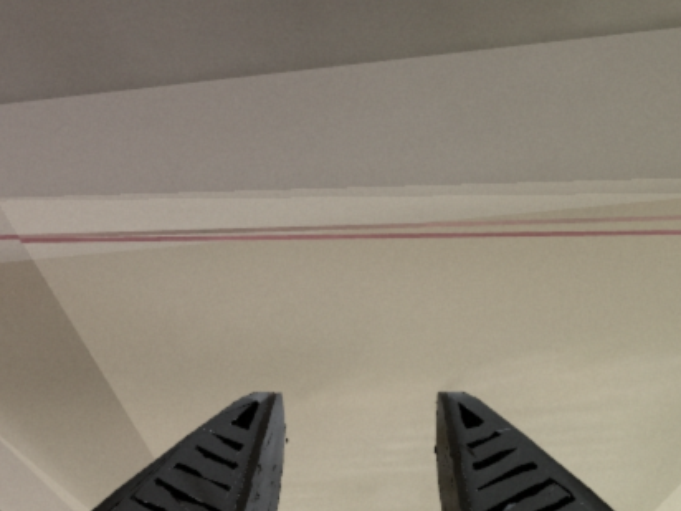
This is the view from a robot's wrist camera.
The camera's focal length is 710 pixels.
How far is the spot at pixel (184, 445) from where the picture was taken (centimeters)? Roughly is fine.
I'd say 9 cm.

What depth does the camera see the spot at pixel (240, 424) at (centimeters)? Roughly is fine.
About 9 cm.

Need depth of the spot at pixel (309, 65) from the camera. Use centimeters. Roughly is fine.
Estimated at 8 cm.

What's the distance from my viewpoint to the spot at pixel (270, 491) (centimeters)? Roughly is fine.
Estimated at 9 cm.

